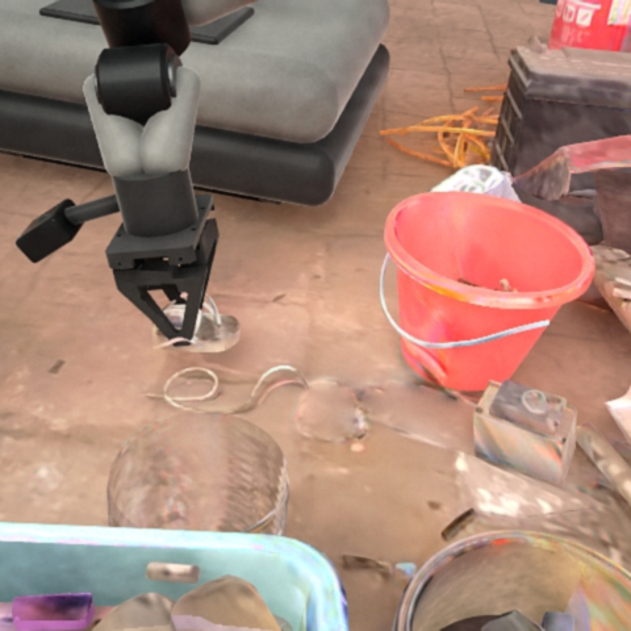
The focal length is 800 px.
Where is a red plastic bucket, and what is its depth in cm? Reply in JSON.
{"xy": [477, 237], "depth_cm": 77.5}
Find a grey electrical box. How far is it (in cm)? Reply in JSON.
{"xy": [508, 423], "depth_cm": 62.5}
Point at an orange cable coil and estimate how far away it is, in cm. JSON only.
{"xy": [485, 118], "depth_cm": 120.9}
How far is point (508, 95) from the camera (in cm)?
100.4
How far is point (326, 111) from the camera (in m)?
0.84
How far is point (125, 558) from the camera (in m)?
0.36
